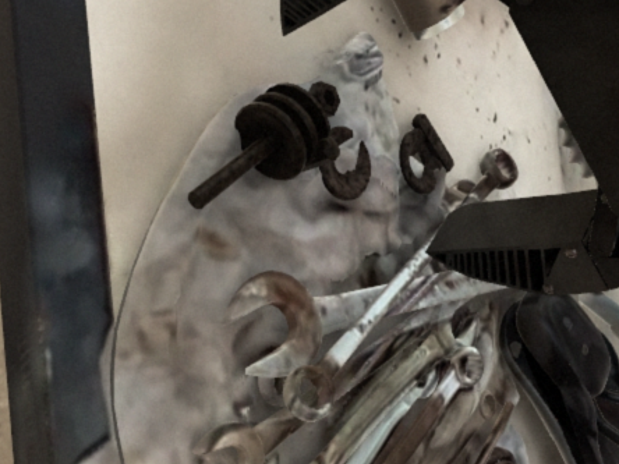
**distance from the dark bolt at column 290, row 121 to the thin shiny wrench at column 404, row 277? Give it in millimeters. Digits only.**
97

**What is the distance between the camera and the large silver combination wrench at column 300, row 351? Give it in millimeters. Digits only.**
279

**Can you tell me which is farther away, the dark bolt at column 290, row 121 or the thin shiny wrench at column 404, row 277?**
thin shiny wrench

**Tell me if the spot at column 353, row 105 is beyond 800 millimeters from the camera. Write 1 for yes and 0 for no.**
0

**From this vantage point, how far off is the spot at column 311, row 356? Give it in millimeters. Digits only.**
281

